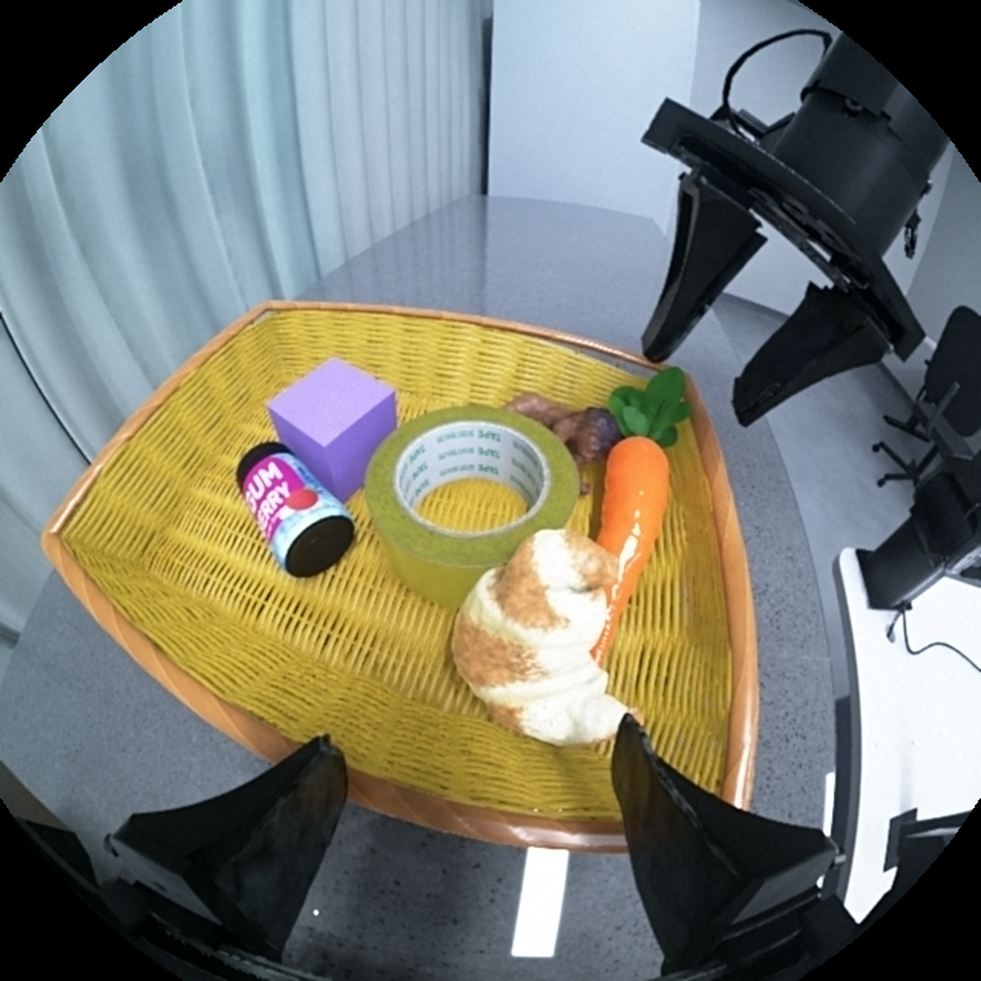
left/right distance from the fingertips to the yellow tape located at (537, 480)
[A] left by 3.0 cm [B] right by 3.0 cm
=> B
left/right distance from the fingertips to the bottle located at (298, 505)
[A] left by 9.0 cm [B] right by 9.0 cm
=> A
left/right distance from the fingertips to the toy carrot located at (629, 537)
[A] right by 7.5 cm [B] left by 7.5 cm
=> A
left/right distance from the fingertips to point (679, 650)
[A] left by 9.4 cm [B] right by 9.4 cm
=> B
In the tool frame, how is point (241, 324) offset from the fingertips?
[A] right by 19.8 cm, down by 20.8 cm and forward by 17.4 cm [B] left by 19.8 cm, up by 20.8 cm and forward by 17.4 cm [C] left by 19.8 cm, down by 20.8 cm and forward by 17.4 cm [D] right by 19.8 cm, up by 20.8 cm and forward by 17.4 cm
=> B
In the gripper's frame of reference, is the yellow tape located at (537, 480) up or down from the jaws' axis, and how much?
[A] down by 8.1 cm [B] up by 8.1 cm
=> B
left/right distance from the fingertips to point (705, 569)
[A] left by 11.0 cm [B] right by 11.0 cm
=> B
